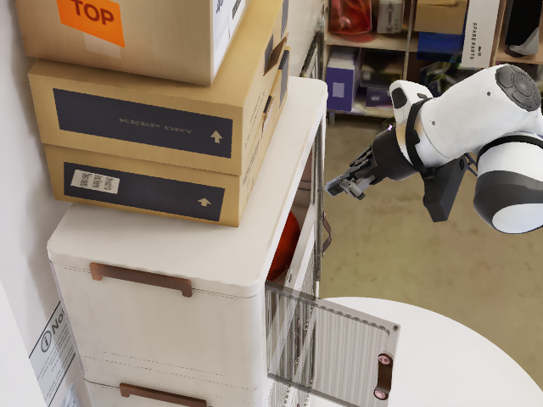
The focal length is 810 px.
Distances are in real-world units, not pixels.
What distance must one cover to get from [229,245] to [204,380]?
0.234 m

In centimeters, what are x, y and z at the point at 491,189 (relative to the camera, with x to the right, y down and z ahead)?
(27.7, -1.8, 101.9)

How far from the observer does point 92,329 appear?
1153 millimetres

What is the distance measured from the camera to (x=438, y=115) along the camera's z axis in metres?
1.055

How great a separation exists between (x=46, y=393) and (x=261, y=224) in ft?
1.397

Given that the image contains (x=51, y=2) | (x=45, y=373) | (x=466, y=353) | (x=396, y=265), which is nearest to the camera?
(x=51, y=2)

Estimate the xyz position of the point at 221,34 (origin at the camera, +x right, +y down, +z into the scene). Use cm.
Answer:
(-6.0, -20.4, 97.6)

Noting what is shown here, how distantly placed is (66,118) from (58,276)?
222mm

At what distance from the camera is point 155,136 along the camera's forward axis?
1.003 m

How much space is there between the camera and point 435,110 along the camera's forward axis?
106.2 cm

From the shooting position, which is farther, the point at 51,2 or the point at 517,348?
the point at 517,348

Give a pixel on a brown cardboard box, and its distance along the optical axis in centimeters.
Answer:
(114, 172), 106.8 centimeters

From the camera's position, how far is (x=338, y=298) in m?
2.069

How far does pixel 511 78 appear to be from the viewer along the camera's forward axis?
1003mm

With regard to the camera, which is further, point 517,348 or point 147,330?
point 517,348

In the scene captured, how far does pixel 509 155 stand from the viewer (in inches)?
40.76

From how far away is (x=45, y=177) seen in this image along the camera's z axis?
3.641 ft

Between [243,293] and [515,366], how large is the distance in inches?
43.49
